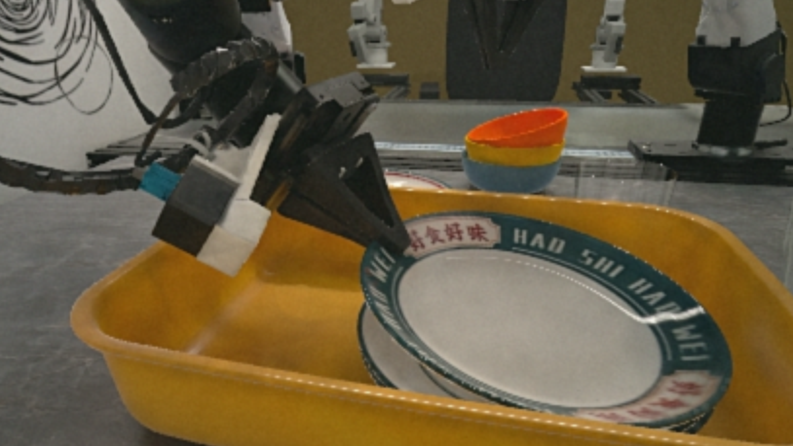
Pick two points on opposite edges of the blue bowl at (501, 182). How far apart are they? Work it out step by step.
Actual size ≈ 10.2 cm
Edge pixels: (464, 169), (554, 176)
Size in pixels = √((554 - 464)² + (176 - 169)²) = 90 px
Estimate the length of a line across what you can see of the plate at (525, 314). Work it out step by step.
Actual size ≈ 19.4 cm
Edge pixels: (360, 287), (728, 344)
Size in pixels = √((728 - 360)² + (344 - 287)²) = 372 px
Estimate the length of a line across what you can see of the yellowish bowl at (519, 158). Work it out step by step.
Actual size ≈ 10.1 cm
Edge pixels: (467, 150), (560, 152)
Size in pixels = √((560 - 467)² + (152 - 150)²) = 93 px
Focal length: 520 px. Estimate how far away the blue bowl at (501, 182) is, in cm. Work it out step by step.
Distance from the camera = focal length × actual size / size in pixels = 520 × 10.2 / 90 = 58.9 cm
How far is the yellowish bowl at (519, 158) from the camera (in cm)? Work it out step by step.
Distance from the camera = focal length × actual size / size in pixels = 520 × 10.1 / 93 = 56.5 cm
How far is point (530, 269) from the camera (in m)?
0.352
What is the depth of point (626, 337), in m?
0.296
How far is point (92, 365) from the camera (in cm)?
33.5
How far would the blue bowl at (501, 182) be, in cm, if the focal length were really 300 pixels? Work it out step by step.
Distance from the camera = focal length × actual size / size in pixels = 300 × 10.2 / 90 = 34.0 cm
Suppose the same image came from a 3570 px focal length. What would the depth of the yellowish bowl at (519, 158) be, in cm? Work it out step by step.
Distance from the camera = focal length × actual size / size in pixels = 3570 × 10.1 / 93 = 387.7 cm
